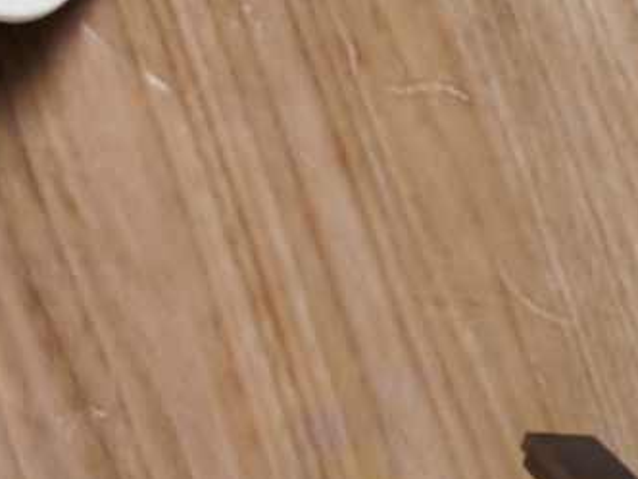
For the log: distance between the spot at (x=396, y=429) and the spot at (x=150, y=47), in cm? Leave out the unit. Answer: 10.2
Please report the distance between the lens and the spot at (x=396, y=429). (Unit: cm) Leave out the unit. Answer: 112.3
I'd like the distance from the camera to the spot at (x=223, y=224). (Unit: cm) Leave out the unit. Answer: 113.4
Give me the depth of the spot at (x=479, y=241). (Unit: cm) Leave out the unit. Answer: 116.7
